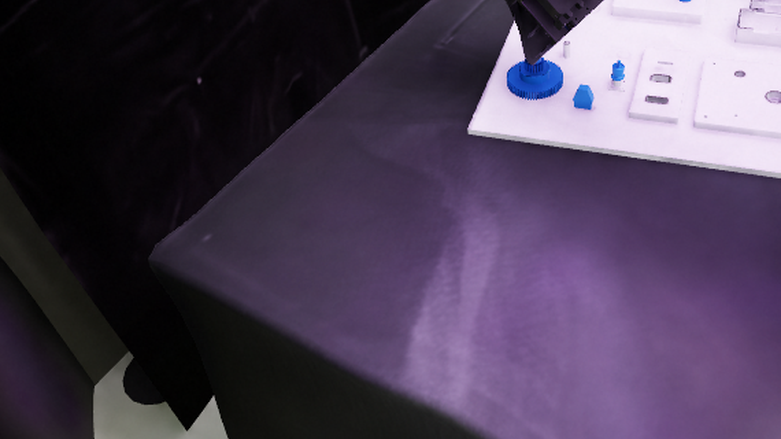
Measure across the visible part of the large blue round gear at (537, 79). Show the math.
Physical size ≈ 6.1 cm
Edges: (506, 79), (563, 79)
Apparent size = 563 − 506 = 57 px
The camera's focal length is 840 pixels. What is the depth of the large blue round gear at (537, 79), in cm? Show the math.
Depth = focal length × physical size ÷ apparent size = 840 × 6.1 ÷ 57 = 89.9 cm
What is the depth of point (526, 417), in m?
0.649
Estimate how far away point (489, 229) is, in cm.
78.9
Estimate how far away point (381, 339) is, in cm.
70.9
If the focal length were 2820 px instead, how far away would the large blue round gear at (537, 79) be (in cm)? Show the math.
Depth = focal length × physical size ÷ apparent size = 2820 × 6.1 ÷ 57 = 301.8 cm
